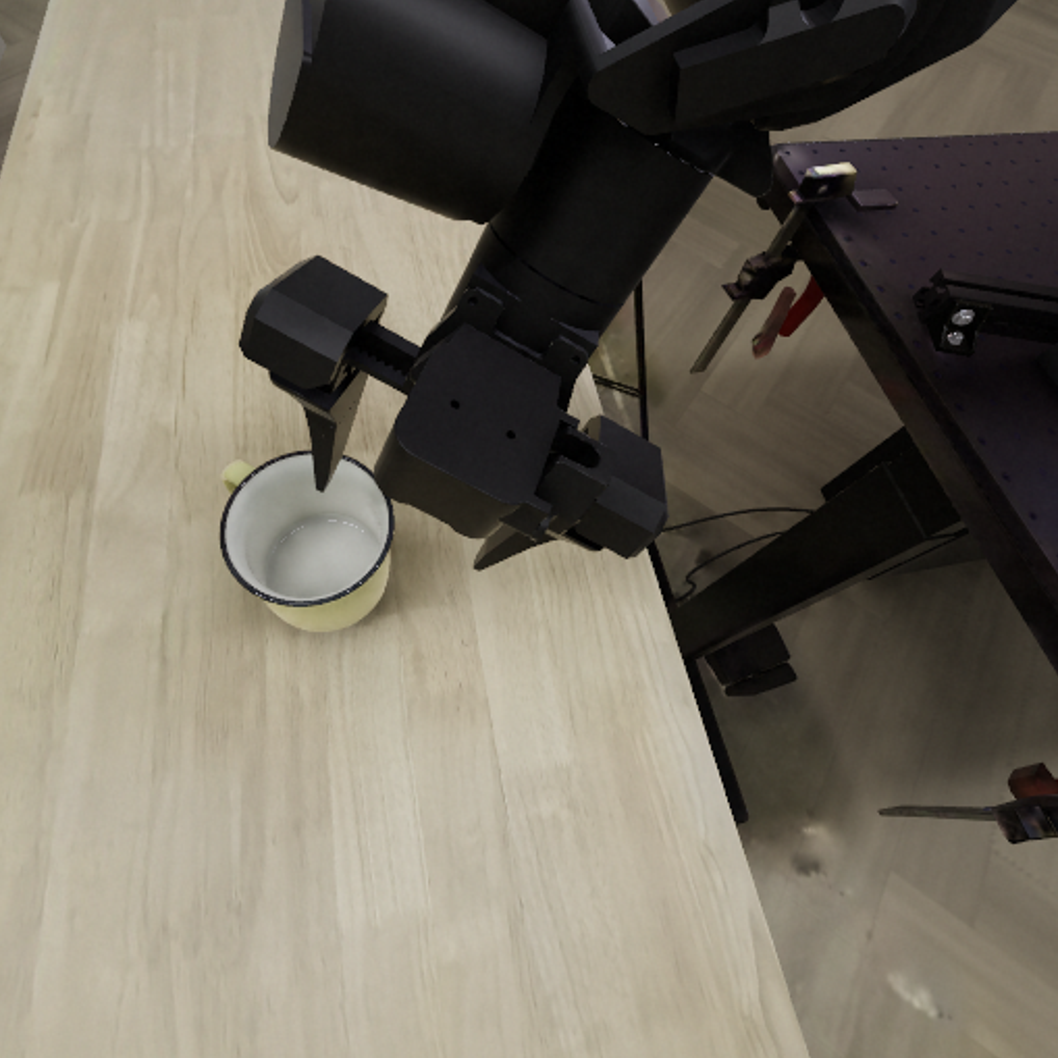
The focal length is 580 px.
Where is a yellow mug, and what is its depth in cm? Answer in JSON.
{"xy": [289, 558], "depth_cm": 39.7}
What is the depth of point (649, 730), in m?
0.378
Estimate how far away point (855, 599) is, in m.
1.200
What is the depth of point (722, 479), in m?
1.303
